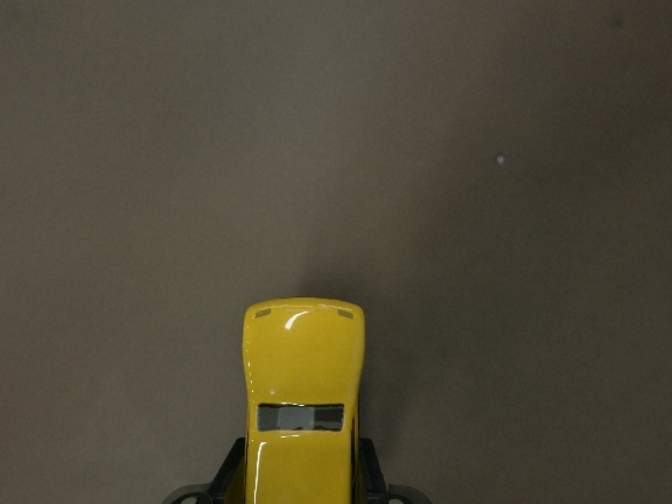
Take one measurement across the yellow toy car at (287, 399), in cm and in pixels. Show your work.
True size ≈ 3.9 cm
Endpoints: (247, 399), (359, 400)
Size in pixels = √((359 − 247)² + (400 − 399)²) = 112 px
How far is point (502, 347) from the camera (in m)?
0.161
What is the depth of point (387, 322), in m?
0.164
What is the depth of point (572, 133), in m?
0.178
